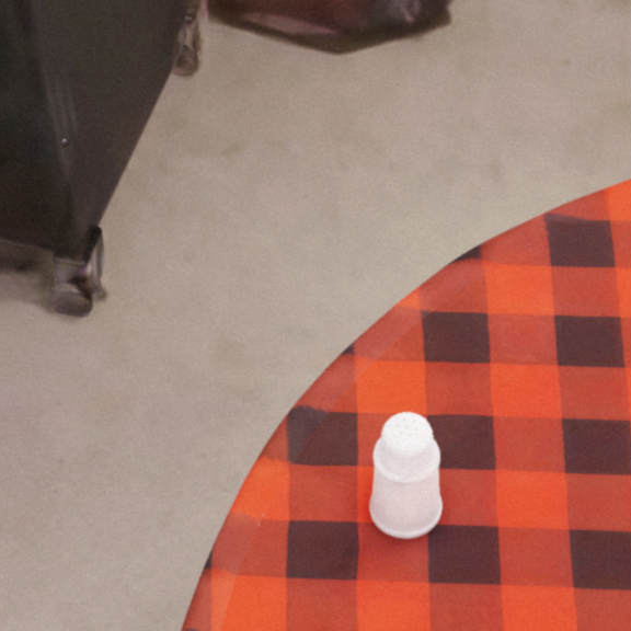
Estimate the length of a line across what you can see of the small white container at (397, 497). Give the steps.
Real size ≈ 3.7 cm
Edge pixels: (373, 475), (439, 475)
Size in pixels = 439 − 373 = 66 px
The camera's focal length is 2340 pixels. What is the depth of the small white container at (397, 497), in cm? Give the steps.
Depth = focal length × real size ÷ size in pixels = 2340 × 3.7 ÷ 66 = 131.2 cm
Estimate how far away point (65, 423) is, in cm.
237.3
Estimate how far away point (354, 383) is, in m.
1.43
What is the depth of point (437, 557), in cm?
133.8
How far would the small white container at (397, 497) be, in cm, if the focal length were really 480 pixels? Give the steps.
Depth = focal length × real size ÷ size in pixels = 480 × 3.7 ÷ 66 = 26.9 cm
